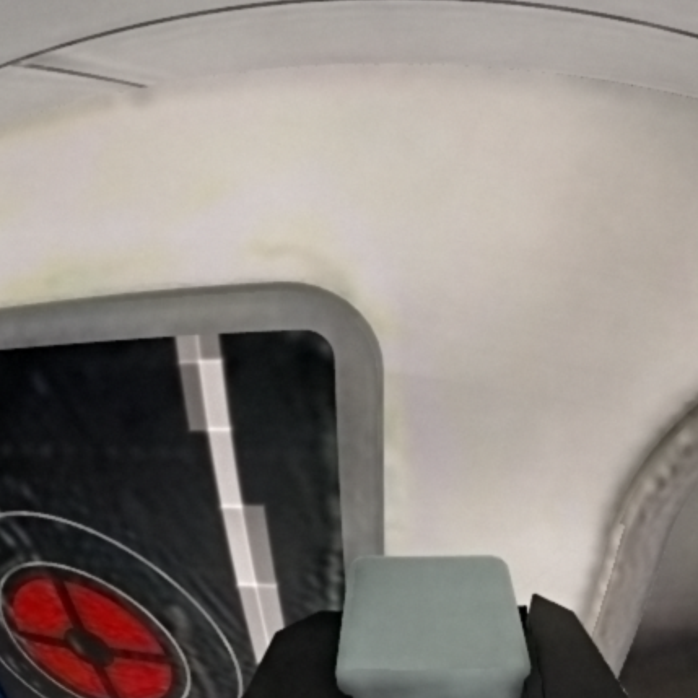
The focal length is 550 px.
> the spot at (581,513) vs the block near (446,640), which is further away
the spot at (581,513)
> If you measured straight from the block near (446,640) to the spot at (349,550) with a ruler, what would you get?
0.046 m
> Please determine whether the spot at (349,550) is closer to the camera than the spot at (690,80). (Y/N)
N
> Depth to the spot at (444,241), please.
0.089 m
